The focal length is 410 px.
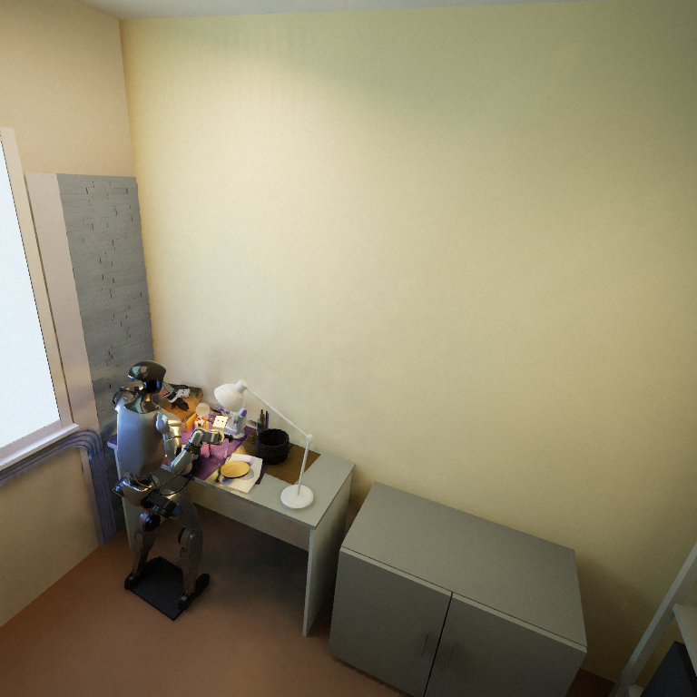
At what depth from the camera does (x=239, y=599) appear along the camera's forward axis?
2122 mm

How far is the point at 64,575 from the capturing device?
2153mm

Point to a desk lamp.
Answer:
(293,500)

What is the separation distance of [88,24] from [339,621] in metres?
2.704

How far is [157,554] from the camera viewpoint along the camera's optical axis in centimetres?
231.6

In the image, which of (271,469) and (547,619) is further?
(271,469)

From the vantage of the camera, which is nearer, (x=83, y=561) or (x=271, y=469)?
(x=271, y=469)

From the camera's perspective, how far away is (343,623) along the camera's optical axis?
1.769m

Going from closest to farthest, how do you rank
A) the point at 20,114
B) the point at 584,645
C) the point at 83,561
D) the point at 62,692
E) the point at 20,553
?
1. the point at 584,645
2. the point at 20,114
3. the point at 62,692
4. the point at 20,553
5. the point at 83,561

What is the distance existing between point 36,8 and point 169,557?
255.8 cm

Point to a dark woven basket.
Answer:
(267, 450)

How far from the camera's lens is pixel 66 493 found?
2.059 meters

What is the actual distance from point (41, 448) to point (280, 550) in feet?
4.469

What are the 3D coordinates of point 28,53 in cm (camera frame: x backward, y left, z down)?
(-149.7, 117.2, -108.3)

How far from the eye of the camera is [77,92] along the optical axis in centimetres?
168.2

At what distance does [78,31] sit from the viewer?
1.634m

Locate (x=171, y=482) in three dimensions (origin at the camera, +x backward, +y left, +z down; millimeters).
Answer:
(-2520, 1095, 826)

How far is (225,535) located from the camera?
2483 millimetres

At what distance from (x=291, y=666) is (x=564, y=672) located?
3.757 ft
